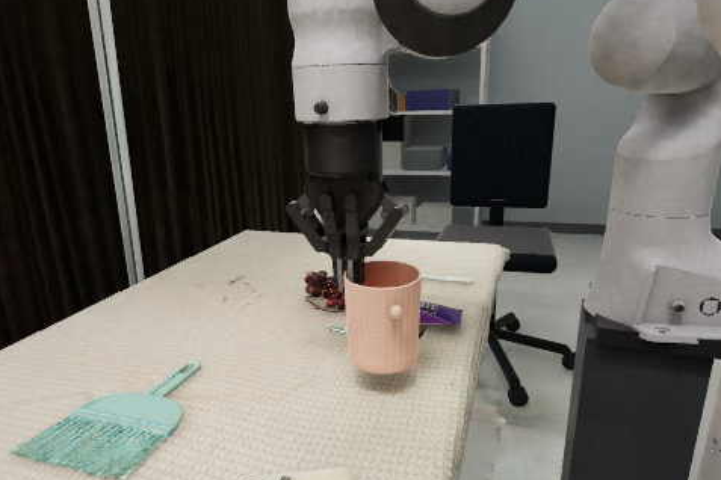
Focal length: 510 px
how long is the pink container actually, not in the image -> approximately 12.1 cm
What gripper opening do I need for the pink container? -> approximately 7.5 cm
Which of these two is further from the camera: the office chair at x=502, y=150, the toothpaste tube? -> the office chair
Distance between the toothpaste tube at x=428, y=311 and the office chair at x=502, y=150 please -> approximately 166.6 cm
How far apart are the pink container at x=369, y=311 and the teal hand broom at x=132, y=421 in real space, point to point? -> approximately 25.2 cm
